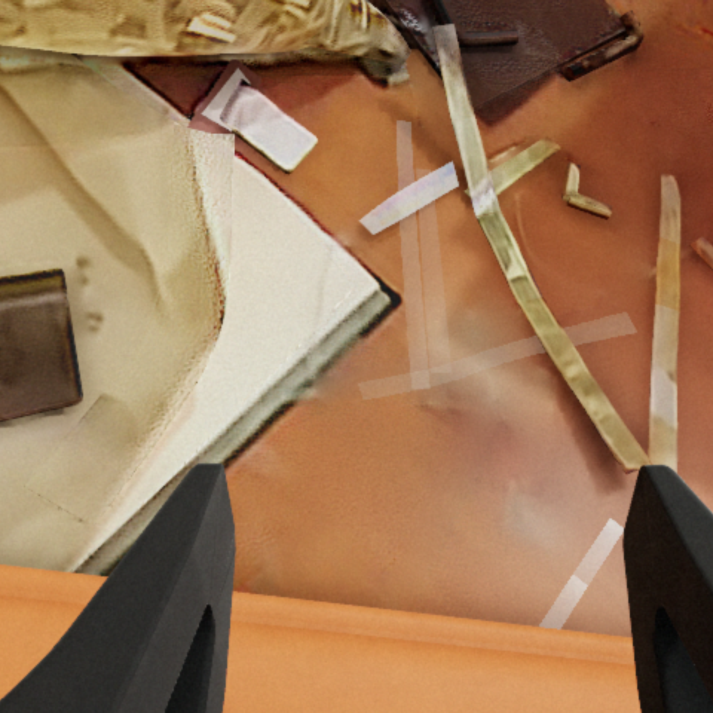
Between the clear strip at (434, 326) and the long yellowish strip at (666, 263), the closer to the fingers is the clear strip.
To line up with the small white paper scrap at (271, 124), the gripper must shift left.
Relative to the gripper, the pale yellow strips at (468, 141) is on the right.
